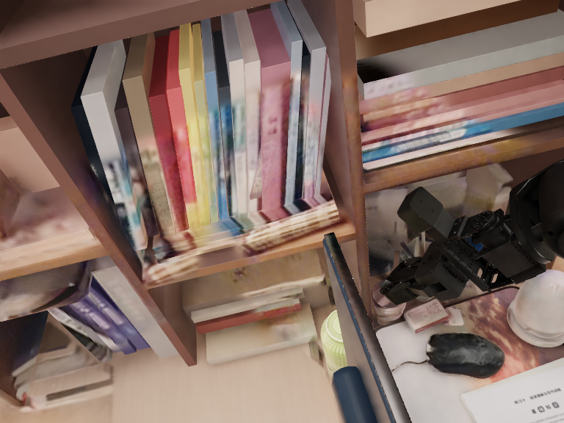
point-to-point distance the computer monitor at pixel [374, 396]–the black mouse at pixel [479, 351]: 0.424 meters.
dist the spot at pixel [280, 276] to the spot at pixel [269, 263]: 0.041 meters.
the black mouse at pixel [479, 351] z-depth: 0.717 meters.
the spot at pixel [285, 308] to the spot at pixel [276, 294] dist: 0.033 meters.
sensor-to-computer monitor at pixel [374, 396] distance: 0.374 meters.
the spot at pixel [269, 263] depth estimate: 0.846 meters.
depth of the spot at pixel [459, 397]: 0.709 meters.
